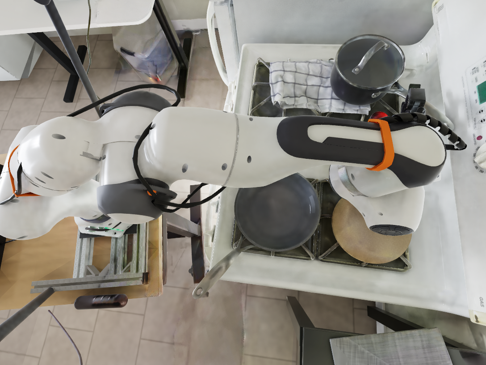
Depth reading at the black saucepan at (354, 92)?

62.7cm

I need the width of the glass saucepan lid.

17.1cm

Camera-to-burner grate at (259, 58) range?

76.9cm

If I drew a straight line from the dark grey frying pan at (282, 228) to the black saucepan at (354, 92), how long would it be?

39.4cm

Estimate how far from the lens the glass saucepan lid is.

60.0cm

